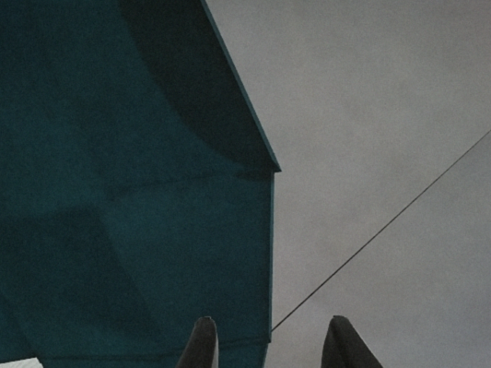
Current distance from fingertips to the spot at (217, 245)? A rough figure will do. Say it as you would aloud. five centimetres
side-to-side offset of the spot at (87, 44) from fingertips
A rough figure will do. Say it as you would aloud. left: six centimetres
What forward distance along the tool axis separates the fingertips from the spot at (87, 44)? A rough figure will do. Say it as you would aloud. five centimetres
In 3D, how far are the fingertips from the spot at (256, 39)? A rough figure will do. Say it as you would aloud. thirty-seven centimetres
